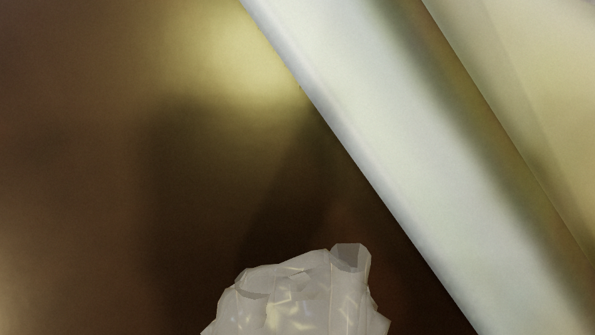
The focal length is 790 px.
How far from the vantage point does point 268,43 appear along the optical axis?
0.11 metres

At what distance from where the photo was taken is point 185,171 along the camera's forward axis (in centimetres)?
11.4

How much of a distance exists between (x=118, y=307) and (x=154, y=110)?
0.03 meters

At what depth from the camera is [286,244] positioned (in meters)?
0.12

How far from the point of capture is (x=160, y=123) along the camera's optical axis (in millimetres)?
111

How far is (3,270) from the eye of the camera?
4.67 inches

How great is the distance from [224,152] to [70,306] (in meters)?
0.04

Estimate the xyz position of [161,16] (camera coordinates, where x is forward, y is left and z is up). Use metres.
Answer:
(0.107, 0.018, 0.020)

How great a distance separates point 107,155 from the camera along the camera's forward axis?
11.3cm

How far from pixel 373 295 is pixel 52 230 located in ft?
0.16

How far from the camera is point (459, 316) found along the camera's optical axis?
0.12m

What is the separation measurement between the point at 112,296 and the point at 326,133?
0.136 feet

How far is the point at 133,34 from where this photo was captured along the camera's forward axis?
107 mm

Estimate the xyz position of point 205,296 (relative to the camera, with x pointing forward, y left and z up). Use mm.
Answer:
(120, 14, -20)

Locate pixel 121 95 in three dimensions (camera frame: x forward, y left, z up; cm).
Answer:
(11.0, 2.4, 1.0)

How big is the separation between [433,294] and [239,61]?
46 millimetres

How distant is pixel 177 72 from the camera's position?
0.11 meters
